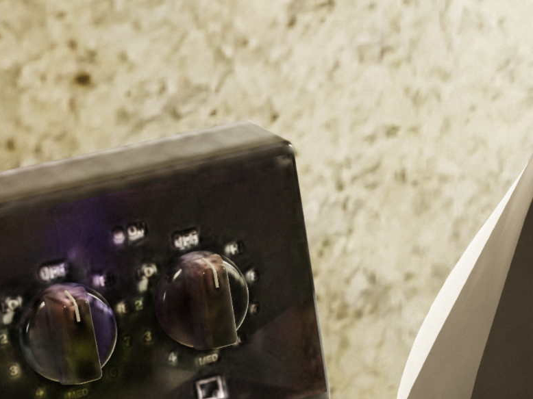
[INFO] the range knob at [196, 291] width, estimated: 0.050 metres.
